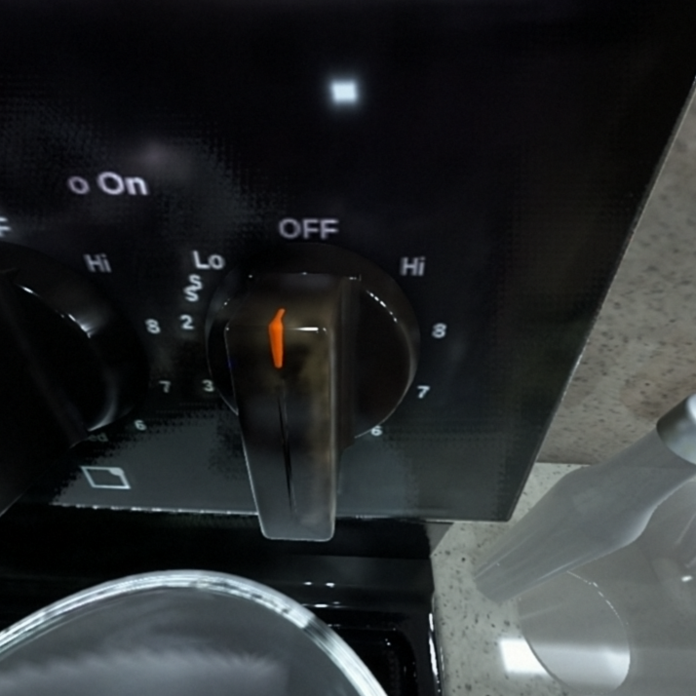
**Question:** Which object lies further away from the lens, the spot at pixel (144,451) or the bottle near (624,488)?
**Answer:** bottle near (624,488)

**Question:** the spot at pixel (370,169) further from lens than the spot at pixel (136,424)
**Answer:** No.

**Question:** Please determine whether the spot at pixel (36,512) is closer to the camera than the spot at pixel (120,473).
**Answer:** No.

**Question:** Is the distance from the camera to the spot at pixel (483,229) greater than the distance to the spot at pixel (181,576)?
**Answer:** No.

